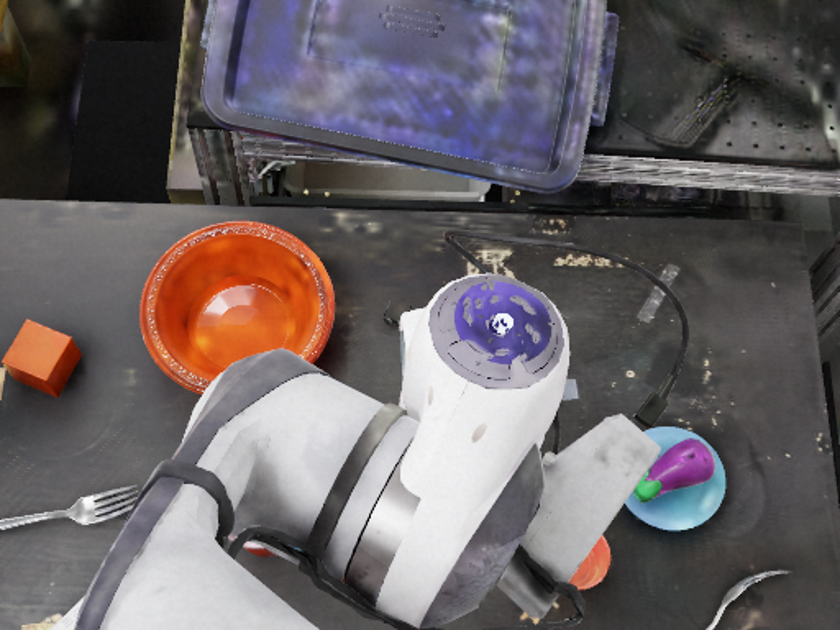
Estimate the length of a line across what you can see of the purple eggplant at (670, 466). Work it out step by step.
Actual span ≈ 3.5 cm
Edge pixels: (665, 451), (678, 488)
Span in the image = √((678 − 665)² + (488 − 451)²) = 39 px
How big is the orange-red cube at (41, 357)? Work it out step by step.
Actual span ≈ 6.0 cm
Edge pixels: (13, 342), (70, 373)
Span in the image = √((70 − 13)² + (373 − 342)²) = 65 px
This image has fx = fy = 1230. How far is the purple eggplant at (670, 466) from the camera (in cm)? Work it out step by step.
Depth = focal length × actual span ÷ span in the image = 1230 × 3.5 ÷ 39 = 110.4 cm
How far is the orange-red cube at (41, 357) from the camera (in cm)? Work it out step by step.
Depth = focal length × actual span ÷ span in the image = 1230 × 6.0 ÷ 65 = 113.5 cm
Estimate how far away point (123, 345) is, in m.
1.166
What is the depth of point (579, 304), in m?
1.198
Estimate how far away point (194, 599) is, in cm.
44.7
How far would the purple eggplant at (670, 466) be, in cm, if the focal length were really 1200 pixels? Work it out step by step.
Depth = focal length × actual span ÷ span in the image = 1200 × 3.5 ÷ 39 = 107.7 cm
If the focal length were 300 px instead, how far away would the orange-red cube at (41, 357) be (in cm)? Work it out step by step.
Depth = focal length × actual span ÷ span in the image = 300 × 6.0 ÷ 65 = 27.7 cm
